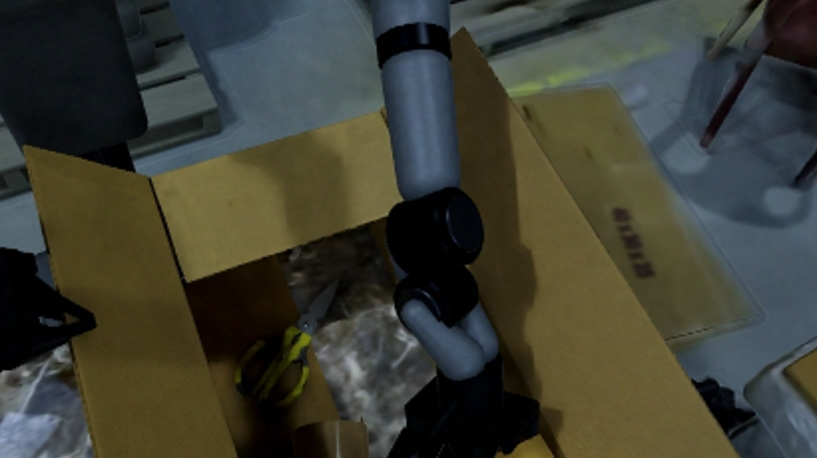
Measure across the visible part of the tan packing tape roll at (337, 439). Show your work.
Physical span ~ 8.8 cm
Edge pixels: (292, 453), (368, 445)
Apparent span = sqrt((368 - 292)**2 + (453 - 445)**2) = 76 px
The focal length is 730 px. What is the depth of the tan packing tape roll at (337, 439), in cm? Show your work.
Distance from the camera = focal length * physical span / apparent span = 730 * 8.8 / 76 = 84.5 cm
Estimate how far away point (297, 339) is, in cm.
98.2
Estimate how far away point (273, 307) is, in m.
1.014
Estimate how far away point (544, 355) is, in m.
0.711
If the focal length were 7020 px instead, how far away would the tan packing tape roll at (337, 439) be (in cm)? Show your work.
Distance from the camera = focal length * physical span / apparent span = 7020 * 8.8 / 76 = 812.8 cm
